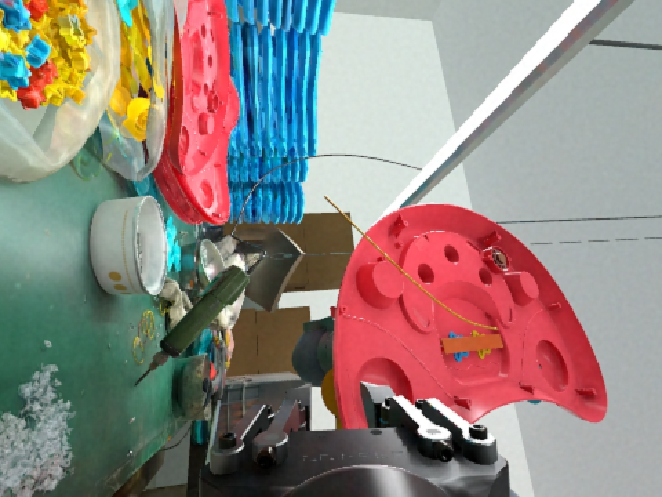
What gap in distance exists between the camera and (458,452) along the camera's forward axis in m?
0.11

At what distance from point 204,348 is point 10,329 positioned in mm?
745

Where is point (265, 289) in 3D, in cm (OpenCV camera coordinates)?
(-24.4, 15.3, 129.8)

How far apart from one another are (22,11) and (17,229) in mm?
171

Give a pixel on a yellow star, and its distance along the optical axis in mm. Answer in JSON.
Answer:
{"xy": [66, 26], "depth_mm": 307}

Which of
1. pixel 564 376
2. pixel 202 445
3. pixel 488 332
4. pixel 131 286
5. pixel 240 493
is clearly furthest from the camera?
pixel 202 445

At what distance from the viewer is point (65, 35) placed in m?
0.31

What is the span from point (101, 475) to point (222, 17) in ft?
2.36

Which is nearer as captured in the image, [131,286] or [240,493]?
[240,493]

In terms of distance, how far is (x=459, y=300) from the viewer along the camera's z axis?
0.36 m

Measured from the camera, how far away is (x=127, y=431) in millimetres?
508

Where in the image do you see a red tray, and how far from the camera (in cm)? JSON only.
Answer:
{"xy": [508, 325], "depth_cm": 36.1}

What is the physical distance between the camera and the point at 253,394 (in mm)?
914

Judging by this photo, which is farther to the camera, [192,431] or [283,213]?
[283,213]

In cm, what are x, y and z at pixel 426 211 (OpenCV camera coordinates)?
(9.9, -3.8, 35.3)

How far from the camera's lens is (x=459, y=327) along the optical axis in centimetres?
33.9

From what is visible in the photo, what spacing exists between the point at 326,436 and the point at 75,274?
0.39 meters

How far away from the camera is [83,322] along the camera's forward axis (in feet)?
1.31

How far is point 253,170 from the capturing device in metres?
1.13
